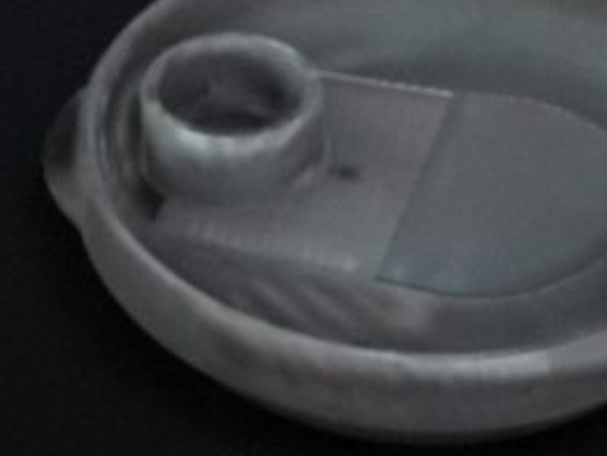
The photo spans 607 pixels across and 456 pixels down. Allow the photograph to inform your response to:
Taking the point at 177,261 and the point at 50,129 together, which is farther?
the point at 50,129

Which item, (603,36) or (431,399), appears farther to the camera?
(603,36)

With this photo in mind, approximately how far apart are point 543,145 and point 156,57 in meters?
0.051

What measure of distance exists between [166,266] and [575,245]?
0.050 meters

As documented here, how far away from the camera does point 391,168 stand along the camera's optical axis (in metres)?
0.494

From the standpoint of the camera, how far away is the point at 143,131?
49.2 centimetres

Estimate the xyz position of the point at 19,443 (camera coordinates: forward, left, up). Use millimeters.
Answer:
(474, 34, -26)

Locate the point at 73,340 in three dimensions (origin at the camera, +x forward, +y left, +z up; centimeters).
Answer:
(48.8, 2.8, -1.4)

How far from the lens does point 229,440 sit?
47.3 centimetres

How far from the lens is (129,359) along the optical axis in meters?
0.484

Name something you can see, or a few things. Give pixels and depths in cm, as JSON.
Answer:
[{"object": "plastic lid", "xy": [482, 166], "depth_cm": 49.3}]

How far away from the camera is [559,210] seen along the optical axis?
486 mm

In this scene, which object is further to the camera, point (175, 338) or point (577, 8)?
point (577, 8)

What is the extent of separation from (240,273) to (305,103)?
0.075ft

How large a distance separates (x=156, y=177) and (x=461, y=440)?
0.180 ft

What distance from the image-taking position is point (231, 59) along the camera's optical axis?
1.638 feet

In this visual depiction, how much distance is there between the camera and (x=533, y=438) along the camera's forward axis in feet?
1.545

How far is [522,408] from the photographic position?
45.7 cm
